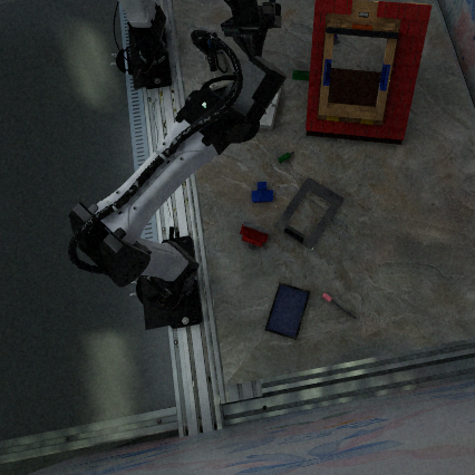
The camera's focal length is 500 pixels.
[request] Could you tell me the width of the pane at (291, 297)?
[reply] That'd be about 7.0 cm.
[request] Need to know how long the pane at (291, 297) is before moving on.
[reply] Approximately 10.9 cm.
